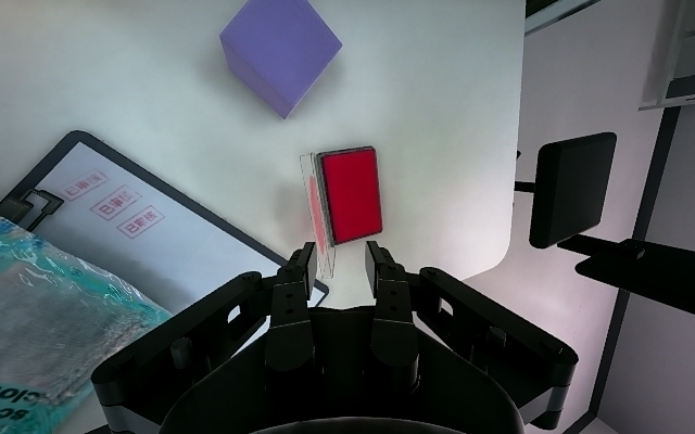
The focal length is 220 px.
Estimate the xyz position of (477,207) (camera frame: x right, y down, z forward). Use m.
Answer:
(0.229, -0.016, 0.394)

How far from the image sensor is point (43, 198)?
188mm

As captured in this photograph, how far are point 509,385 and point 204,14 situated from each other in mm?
325

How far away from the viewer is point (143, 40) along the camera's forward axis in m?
0.194

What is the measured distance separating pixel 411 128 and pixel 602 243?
1139mm

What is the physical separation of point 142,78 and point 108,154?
75 millimetres

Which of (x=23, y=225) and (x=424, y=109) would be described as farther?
(x=424, y=109)

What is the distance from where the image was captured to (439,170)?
345 mm

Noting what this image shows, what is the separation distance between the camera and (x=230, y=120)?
23.1 centimetres

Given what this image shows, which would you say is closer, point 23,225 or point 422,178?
point 23,225

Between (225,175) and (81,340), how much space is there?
0.196 metres

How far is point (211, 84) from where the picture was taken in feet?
0.716

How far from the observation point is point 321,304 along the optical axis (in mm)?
321

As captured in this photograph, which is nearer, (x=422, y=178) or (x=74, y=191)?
(x=74, y=191)

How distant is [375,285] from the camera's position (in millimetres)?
124

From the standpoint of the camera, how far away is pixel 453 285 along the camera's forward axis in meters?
0.097

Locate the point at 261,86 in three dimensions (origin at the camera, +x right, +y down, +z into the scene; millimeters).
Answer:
(-76, -116, 198)
